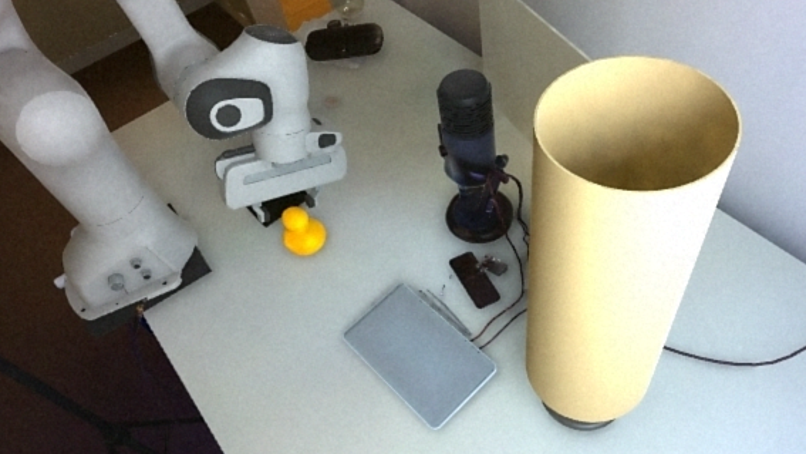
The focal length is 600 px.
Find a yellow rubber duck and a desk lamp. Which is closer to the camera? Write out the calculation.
Yellow rubber duck: pixel (304, 235), depth ≈ 98.7 cm
Desk lamp: pixel (624, 192), depth ≈ 38.0 cm
Comparison: 38.0 < 98.7
Closer to the camera: desk lamp
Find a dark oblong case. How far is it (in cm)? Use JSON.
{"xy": [353, 36], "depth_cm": 125.3}
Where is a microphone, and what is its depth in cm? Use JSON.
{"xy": [468, 111], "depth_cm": 75.8}
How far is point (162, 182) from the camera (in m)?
1.145
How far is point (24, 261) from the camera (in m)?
2.092
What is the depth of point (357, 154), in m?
1.122
